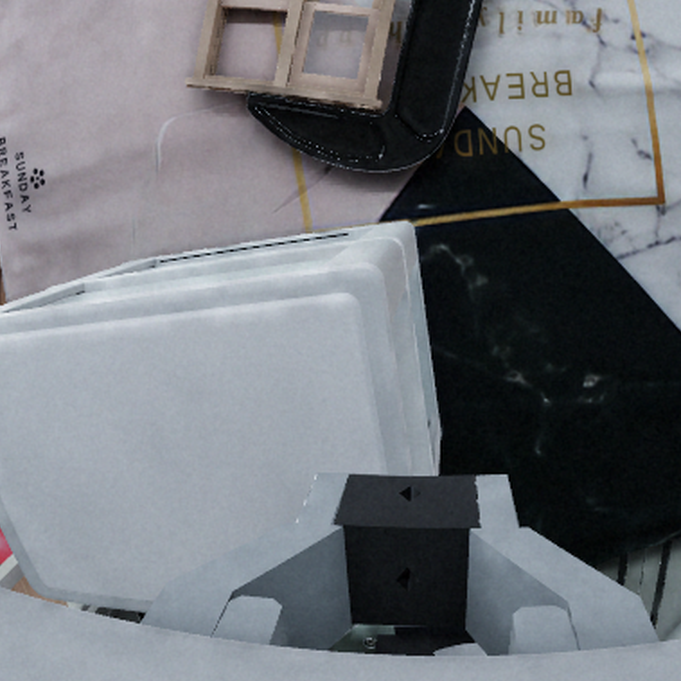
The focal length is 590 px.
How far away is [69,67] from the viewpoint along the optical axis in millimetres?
410

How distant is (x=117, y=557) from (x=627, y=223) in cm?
38.1

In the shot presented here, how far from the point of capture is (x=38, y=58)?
413 millimetres

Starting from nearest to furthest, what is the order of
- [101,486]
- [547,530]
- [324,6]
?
[101,486]
[324,6]
[547,530]

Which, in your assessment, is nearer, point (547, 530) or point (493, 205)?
point (493, 205)

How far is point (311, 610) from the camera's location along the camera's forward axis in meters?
0.070

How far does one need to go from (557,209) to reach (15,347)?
1.119ft

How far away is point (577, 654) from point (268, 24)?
425mm

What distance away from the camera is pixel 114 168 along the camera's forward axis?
42.6 centimetres

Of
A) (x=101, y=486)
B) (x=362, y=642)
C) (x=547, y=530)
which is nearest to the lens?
(x=101, y=486)

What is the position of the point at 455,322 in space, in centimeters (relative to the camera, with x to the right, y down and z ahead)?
(8.2, -1.3, 41.1)

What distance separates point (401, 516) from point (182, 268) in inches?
10.81

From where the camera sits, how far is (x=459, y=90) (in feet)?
1.142

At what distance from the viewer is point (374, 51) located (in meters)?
0.350

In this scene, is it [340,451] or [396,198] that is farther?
[396,198]

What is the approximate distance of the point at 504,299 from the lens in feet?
1.313

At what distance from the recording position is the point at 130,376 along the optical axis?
9.42 inches

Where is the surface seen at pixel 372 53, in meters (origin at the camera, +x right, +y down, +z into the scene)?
(0.017, -0.187, 0.351)

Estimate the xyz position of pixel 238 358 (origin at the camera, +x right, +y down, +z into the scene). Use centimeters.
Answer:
(-4.0, 0.7, 22.7)

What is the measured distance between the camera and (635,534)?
43.0 cm

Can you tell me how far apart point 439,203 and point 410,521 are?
342 millimetres

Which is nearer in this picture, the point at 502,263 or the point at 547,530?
the point at 502,263

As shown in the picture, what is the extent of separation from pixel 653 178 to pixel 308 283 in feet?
0.929
